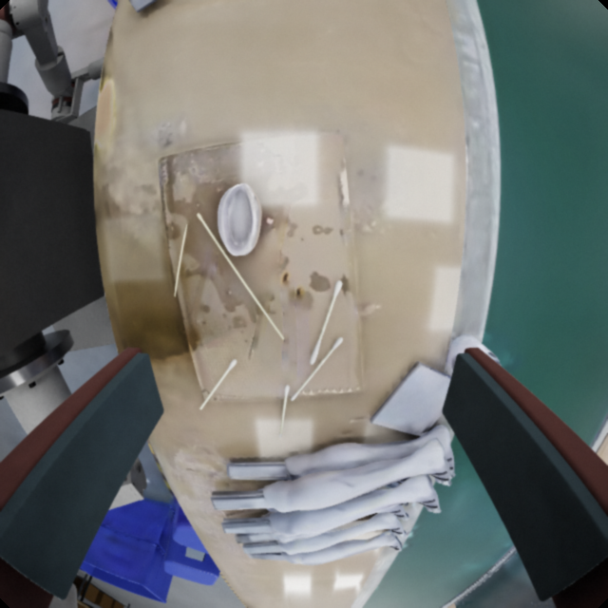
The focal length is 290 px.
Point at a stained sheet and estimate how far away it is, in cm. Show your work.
Pixel: (318, 251)
Endpoints: (173, 278), (354, 260)
Apparent size = √((354 - 173)² + (278 - 260)²) = 182 px
Physical size ≈ 13.6 cm
Distance from the camera = focal length · physical size / apparent size = 290 · 13.6 / 182 = 21.7 cm
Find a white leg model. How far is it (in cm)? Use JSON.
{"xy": [293, 492], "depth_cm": 21.4}
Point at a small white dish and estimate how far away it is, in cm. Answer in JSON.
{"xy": [232, 206], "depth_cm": 18.4}
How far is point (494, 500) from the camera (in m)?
0.041
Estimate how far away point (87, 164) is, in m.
0.322
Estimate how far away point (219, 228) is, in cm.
18.2
